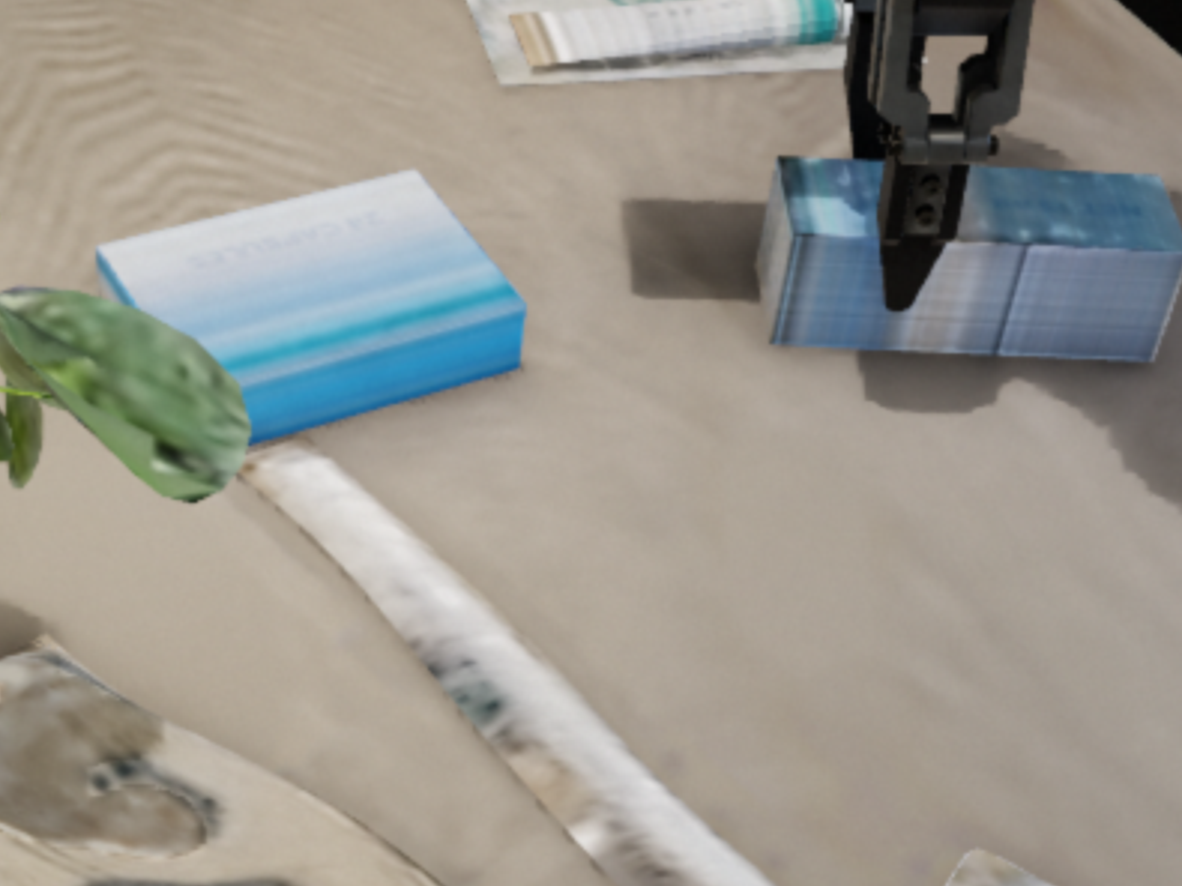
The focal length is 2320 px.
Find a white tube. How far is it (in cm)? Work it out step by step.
Position in the image: (593, 40)
Endpoints: (517, 40), (843, 13)
Apparent span = √((843 − 517)² + (40 − 13)²) = 327 px
Real span ≈ 11.4 cm
Depth = focal length × real span / apparent span = 2320 × 11.4 / 327 = 80.9 cm
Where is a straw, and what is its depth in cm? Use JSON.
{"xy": [483, 663], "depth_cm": 58.2}
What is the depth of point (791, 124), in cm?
78.0
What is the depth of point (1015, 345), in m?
0.695
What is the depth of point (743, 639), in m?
0.603
